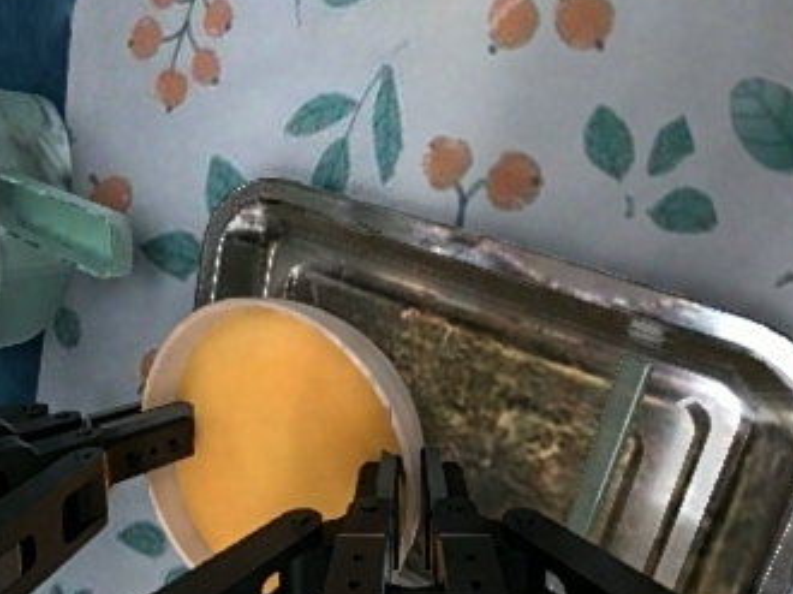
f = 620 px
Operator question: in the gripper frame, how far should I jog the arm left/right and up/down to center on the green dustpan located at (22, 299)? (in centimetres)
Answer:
Left 20.2 cm and up 3.8 cm
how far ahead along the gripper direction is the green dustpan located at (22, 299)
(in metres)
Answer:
0.121 m
